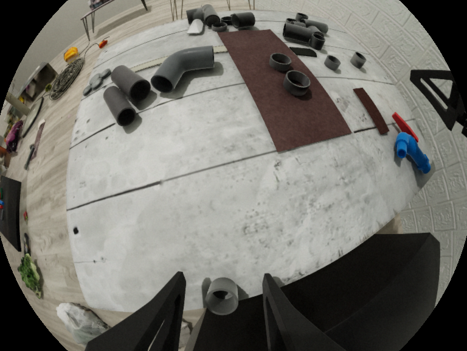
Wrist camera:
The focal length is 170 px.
remaining stroke from the fingertips to the blue plastic valve: 3.0 in
fingertip advance needed to reach the large brown sheet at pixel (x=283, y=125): 3.8 in
gripper translation to the grey pipe elbow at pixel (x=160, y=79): 3.2 in left, 5.6 in up, 5.1 in forward
fingertip plane to the grey ring coupling at pixel (x=298, y=92): 4.6 in
the large brown sheet left-right offset from the jaws: 2.2 in right
the blue plastic valve side-to-side offset from the jaws: 9.2 in right
